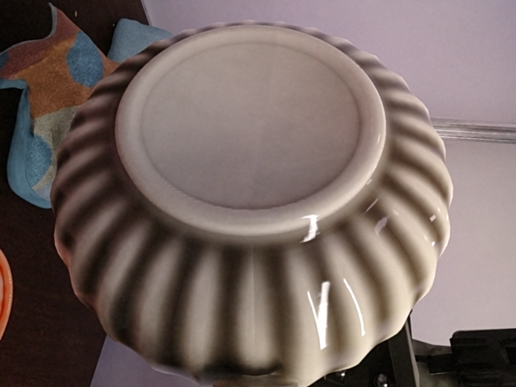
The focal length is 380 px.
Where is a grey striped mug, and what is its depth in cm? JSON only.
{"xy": [333, 205], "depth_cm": 6.8}
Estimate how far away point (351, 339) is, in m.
0.07
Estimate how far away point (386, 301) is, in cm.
7.1
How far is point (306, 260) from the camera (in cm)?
6.7
